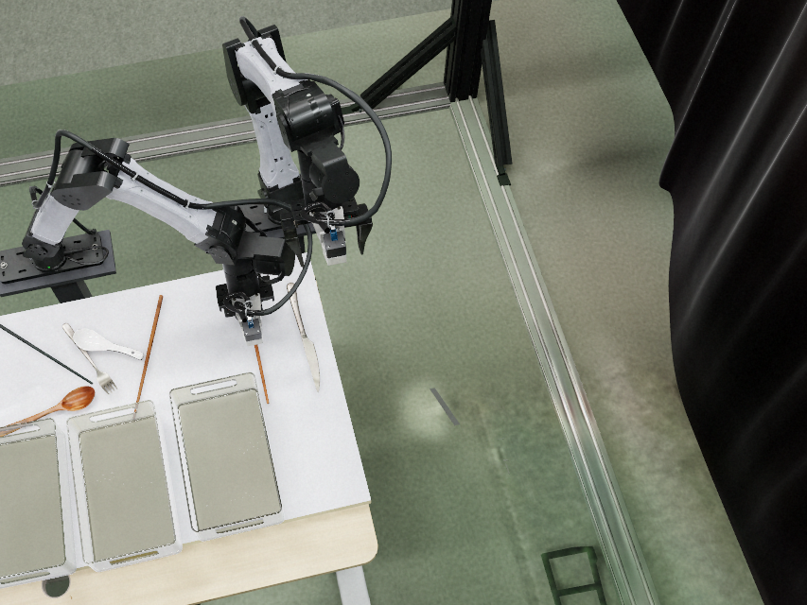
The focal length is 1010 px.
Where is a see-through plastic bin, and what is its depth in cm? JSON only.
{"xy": [129, 458], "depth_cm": 178.8}
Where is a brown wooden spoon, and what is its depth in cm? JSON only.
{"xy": [70, 402], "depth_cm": 183.6}
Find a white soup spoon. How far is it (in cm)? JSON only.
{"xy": [89, 337], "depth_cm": 188.9}
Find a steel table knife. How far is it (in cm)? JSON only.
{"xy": [313, 366], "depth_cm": 186.1}
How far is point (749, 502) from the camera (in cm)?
226.1
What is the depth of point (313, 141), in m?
1.477
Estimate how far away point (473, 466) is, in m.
2.446
